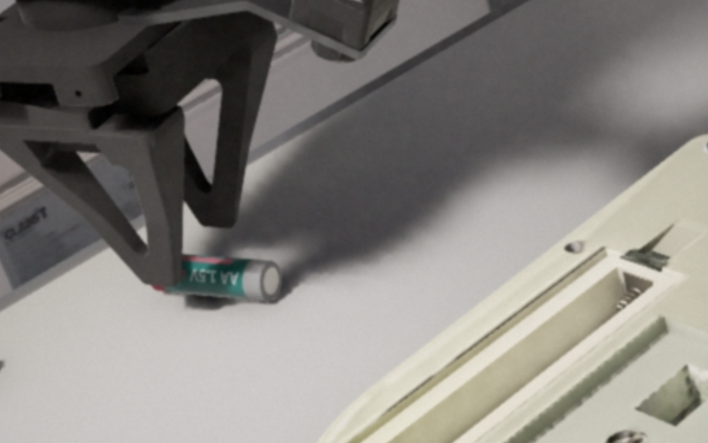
Q1. Say the depth of the green battery near (x=220, y=278).
[1] 581 millimeters
[2] 297 millimeters
A1. [1]

Q2. For the spot at pixel (x=578, y=389) and the spot at pixel (x=329, y=169), which is farther from the camera?
[1] the spot at pixel (x=578, y=389)
[2] the spot at pixel (x=329, y=169)
A2. [2]

Q3. Give me the depth of the spot at pixel (x=88, y=331).
[1] 392 millimeters
[2] 594 millimeters
A3. [2]

Q4. Please give distance of the spot at pixel (x=329, y=169) from the green battery near (x=220, y=278).
[1] 35 millimeters
[2] 22 millimeters
[3] 92 millimeters
[4] 57 millimeters
A4. [3]

